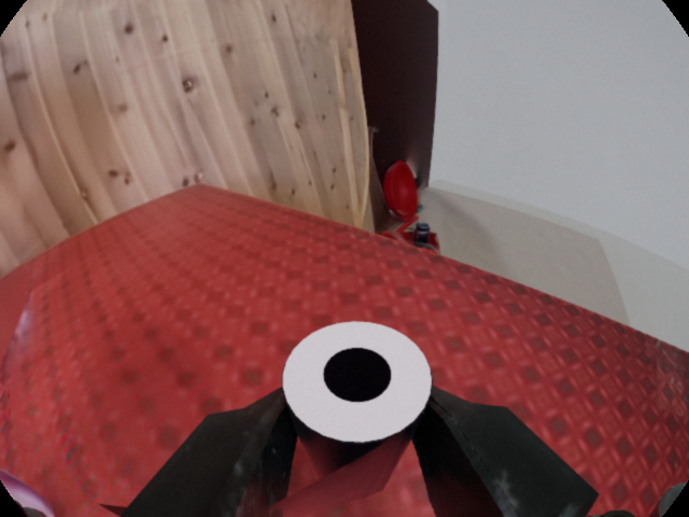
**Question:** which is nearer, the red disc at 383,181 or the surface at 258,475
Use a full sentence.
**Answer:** For the red disc at 383,181 versus the surface at 258,475, closer to the camera is the surface at 258,475.

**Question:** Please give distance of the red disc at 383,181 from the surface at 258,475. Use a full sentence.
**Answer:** The Euclidean distance from the red disc at 383,181 to the surface at 258,475 measures 196.4cm.

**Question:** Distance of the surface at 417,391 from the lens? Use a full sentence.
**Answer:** The range from the camera to the surface at 417,391 is 4.6cm.

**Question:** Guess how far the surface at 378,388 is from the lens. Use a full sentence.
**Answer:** Looking through the camera, the surface at 378,388 is about 6.0cm away.

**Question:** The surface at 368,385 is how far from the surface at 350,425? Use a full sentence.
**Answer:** Between the surface at 350,425 and the surface at 368,385, the distance is 2.2cm.

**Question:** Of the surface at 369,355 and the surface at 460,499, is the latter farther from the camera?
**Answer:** No

